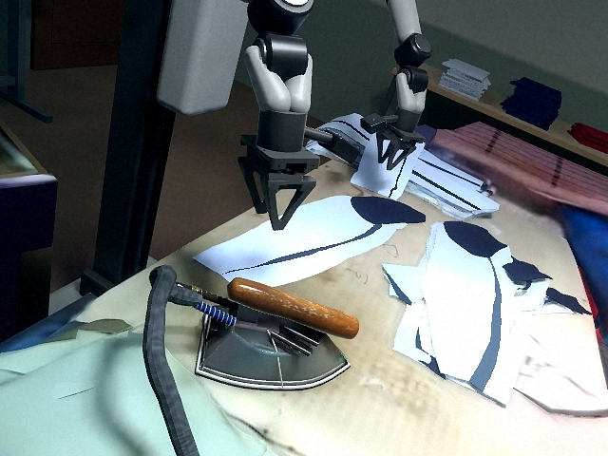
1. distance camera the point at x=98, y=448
Estimated at 44.6 cm.
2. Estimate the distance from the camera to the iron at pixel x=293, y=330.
I'd say 60.2 cm.
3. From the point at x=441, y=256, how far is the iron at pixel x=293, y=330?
Somewhere around 52.5 cm.
